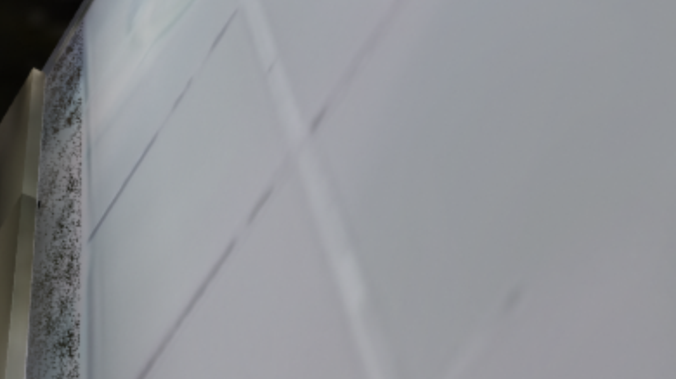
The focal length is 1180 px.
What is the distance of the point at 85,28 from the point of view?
0.537 metres

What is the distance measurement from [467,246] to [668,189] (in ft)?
0.144

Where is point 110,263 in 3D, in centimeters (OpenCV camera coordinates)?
(-6.7, 2.2, 35.3)

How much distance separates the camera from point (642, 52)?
0.172 m

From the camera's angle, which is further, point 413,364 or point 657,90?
point 413,364

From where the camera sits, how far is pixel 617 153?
16.7 cm

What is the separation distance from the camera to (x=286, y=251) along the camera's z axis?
0.820ft

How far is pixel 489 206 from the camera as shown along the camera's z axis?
19.0 centimetres

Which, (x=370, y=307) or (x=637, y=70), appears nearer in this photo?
(x=637, y=70)

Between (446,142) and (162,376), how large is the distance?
106 mm

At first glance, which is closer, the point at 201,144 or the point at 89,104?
the point at 201,144

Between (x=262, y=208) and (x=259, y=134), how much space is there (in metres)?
0.029

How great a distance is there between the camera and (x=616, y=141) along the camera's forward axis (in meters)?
0.169

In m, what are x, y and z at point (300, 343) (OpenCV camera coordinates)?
(-0.007, 0.029, 0.227)

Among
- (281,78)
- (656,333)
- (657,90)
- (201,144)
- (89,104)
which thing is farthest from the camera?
(89,104)

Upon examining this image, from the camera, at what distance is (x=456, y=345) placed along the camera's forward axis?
0.595 feet

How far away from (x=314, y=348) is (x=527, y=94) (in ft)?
0.208

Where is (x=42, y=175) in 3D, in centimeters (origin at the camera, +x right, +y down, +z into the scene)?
(-11.8, -0.6, 48.3)

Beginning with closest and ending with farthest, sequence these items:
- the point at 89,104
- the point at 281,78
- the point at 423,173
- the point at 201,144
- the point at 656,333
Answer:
1. the point at 656,333
2. the point at 423,173
3. the point at 281,78
4. the point at 201,144
5. the point at 89,104

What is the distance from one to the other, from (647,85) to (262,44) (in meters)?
0.168

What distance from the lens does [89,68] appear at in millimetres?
495

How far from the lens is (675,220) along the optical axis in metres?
0.151

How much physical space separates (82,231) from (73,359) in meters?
0.063
